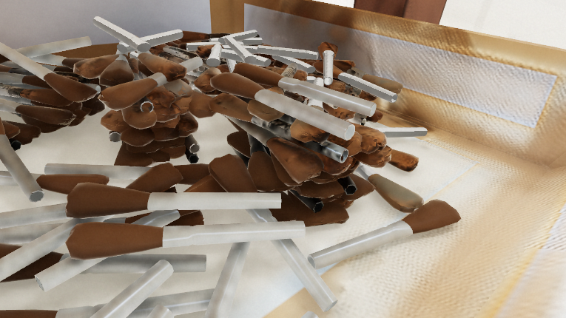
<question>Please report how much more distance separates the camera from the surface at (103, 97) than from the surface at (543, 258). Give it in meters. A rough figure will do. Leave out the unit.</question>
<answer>0.02</answer>
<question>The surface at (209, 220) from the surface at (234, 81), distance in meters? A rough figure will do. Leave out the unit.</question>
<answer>0.05</answer>
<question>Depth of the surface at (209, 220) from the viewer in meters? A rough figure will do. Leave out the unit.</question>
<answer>0.12</answer>
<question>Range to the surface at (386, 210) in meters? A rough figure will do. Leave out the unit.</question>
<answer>0.13</answer>
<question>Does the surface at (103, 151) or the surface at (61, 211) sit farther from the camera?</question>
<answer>surface at (103, 151)</answer>
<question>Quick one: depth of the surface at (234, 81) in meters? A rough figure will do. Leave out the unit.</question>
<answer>0.12</answer>
